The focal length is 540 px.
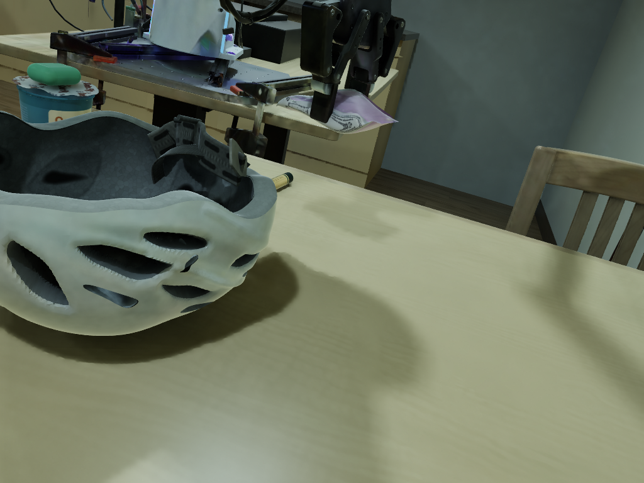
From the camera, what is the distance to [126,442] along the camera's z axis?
12.42 inches

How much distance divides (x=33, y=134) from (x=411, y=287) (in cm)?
37.7

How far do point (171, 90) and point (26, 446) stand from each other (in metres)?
0.760

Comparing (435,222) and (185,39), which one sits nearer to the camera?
(435,222)

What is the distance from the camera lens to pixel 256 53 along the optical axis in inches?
58.51

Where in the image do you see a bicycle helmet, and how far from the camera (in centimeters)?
[125,255], 32.3 centimeters

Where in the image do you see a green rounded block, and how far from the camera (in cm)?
(51, 72), 64.0 cm

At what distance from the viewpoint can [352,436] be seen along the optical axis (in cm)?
35.8

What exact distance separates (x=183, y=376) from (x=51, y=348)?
0.304ft

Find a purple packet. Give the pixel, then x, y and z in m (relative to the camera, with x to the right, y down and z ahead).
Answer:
[359, 118], at (0.035, -0.114, 0.498)

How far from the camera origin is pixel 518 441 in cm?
38.9

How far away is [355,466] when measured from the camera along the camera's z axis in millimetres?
336

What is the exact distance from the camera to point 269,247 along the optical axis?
58.2 centimetres

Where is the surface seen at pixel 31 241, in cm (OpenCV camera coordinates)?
(-15.4, 0.0, 28.6)

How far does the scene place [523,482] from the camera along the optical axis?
35.4 cm

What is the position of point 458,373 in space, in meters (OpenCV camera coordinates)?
(0.113, 0.110, 0.448)

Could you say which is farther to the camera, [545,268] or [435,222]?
[435,222]

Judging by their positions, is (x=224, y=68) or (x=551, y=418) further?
(x=224, y=68)

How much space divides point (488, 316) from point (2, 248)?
1.429 ft

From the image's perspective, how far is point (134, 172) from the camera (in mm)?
502

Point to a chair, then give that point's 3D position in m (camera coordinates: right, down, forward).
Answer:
(578, 165), at (0.448, -0.133, 0.940)
